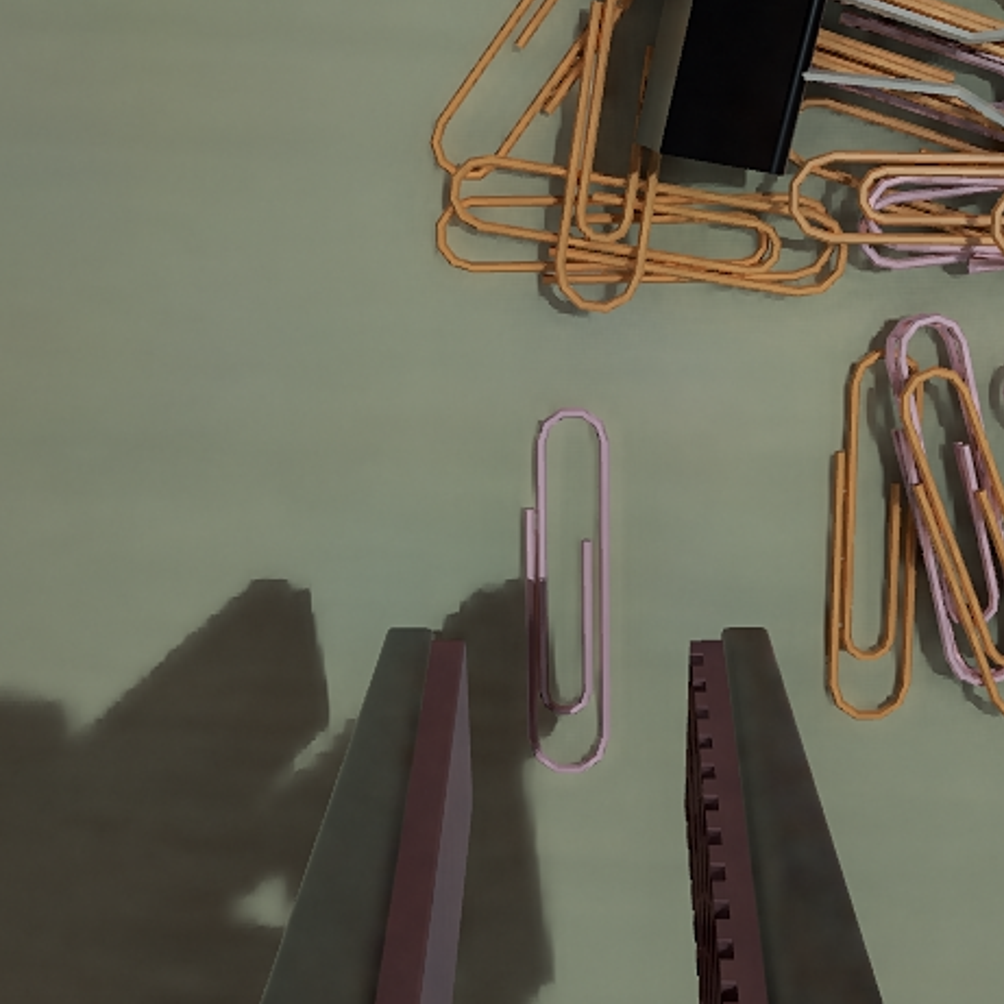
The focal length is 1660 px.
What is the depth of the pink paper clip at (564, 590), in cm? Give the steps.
Physical size: about 1.0 cm
Edge pixels: (524, 590), (609, 590)
Size in pixels = 609 - 524 = 85 px
Depth = focal length * physical size / size in pixels = 1660 * 1.0 / 85 = 19.5 cm
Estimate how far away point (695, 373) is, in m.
0.20
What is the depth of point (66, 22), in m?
0.19
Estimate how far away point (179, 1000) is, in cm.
21.9
